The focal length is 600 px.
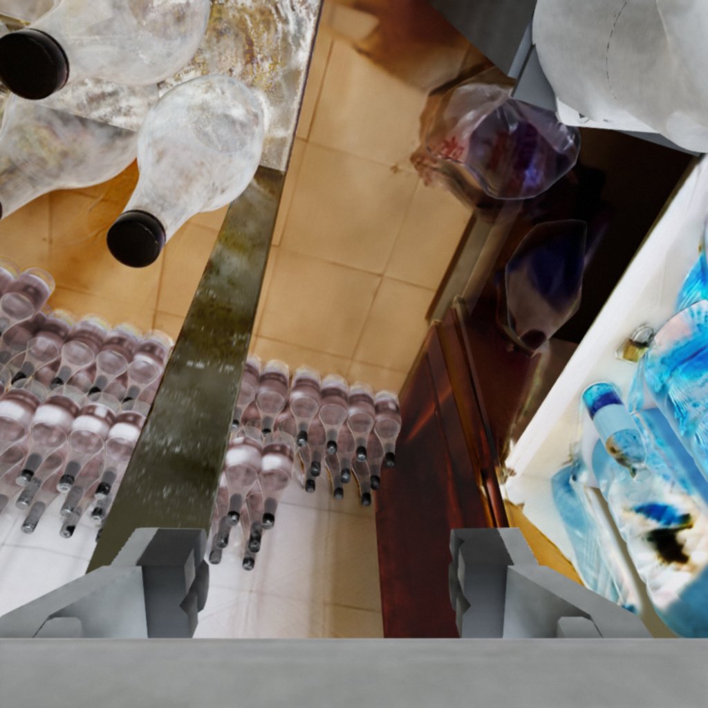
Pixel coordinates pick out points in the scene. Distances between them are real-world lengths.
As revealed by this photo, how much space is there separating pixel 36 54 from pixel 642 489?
103.6 centimetres

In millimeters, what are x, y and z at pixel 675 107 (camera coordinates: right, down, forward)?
(165, -126, 309)

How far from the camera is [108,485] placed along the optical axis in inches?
56.18

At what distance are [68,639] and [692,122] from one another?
0.35 meters

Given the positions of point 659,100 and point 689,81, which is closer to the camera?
point 689,81

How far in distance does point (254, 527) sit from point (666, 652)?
1581mm

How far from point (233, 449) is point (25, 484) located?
49.3cm

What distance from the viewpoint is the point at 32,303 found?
1.64m

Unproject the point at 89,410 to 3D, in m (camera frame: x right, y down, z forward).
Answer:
(-0.680, 0.145, 1.548)

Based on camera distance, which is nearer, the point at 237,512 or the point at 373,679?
the point at 373,679

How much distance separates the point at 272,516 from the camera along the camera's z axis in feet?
4.93

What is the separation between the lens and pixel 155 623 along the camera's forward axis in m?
0.12

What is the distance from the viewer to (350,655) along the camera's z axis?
79mm

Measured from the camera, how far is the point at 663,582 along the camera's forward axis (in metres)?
0.92

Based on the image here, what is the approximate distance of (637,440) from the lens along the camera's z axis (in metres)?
0.97

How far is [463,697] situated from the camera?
72 millimetres

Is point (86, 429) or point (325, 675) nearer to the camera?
point (325, 675)
